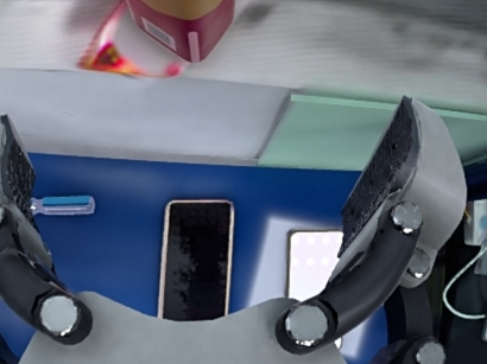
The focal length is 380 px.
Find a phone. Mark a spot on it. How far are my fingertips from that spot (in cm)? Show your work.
Where the fingertips would meet: pixel (198, 93), depth ≈ 12.9 cm
Phone: pixel (195, 234), depth ≈ 43.2 cm
Ahead = object depth - fingertip depth = 43.2 - 12.9 = 30.3 cm
Right of the fingertips ≈ 0.1 cm
Down from the fingertips ≈ 13.3 cm
Distance = √(ahead² + right² + down²) = √(30.3² + 0.1² + 13.3²) = 33.1 cm
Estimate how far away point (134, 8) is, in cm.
22.4
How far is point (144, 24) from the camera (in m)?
0.235
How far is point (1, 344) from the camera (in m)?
0.077
